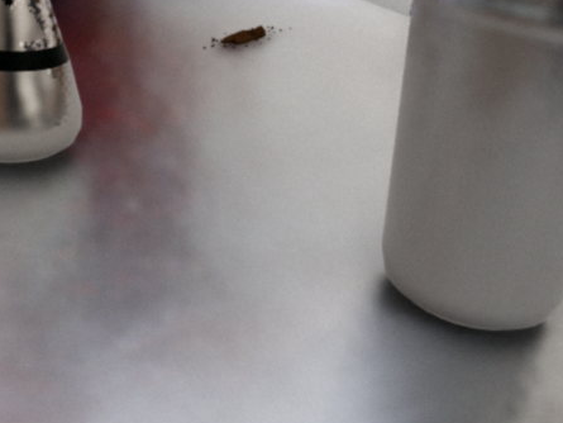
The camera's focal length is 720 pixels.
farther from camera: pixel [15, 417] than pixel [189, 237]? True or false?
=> false
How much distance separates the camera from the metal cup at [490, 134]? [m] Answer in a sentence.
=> It's roughly 0.135 metres from the lens.
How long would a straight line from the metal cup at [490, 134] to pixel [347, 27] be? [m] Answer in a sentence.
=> It's about 0.332 metres.
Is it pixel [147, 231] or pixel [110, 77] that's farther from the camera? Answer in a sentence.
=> I think pixel [110, 77].
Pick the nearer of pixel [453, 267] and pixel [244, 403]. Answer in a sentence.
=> I'd say pixel [244, 403].
